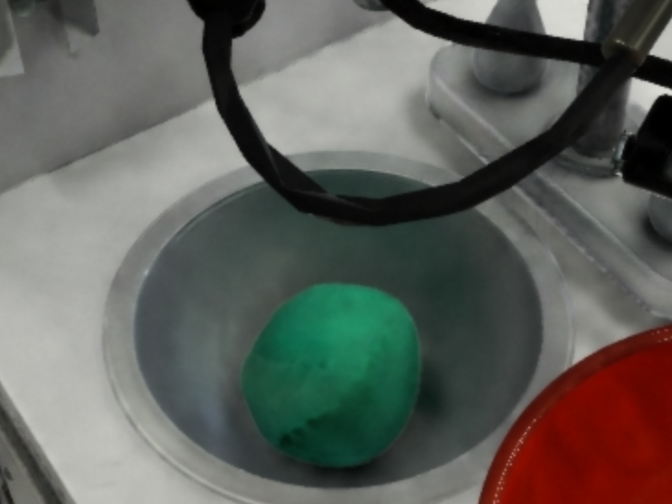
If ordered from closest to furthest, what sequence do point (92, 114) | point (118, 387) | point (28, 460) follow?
1. point (118, 387)
2. point (28, 460)
3. point (92, 114)

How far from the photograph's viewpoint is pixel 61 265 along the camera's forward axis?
1.599 feet

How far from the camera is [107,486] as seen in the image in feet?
1.397

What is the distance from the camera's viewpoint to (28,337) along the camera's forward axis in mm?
465

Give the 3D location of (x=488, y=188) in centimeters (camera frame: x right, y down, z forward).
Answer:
(2.7, -1.1, 23.7)

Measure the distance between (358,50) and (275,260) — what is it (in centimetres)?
10.1

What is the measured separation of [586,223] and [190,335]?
15.5 cm

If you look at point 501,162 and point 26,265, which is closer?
point 501,162

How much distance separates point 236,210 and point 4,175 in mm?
90

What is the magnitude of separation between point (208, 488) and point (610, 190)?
18.2 cm

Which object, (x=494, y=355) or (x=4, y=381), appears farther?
(x=494, y=355)

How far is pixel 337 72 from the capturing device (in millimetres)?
557

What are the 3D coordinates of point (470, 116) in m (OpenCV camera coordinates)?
(0.052, -0.053, 0.515)

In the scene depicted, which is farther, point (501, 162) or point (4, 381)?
point (4, 381)

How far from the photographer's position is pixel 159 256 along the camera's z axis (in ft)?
1.608

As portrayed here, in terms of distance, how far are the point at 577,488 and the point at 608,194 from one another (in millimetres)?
148

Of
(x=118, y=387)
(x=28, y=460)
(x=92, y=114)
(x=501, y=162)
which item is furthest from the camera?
(x=92, y=114)

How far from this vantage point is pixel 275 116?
1.769 ft

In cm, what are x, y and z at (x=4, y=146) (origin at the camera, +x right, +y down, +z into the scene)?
(-12.5, -4.0, 49.9)

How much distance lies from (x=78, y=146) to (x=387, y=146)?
0.400ft

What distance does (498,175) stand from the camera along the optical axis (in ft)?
0.776

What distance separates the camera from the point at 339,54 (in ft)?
1.853

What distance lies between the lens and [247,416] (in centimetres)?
51.2
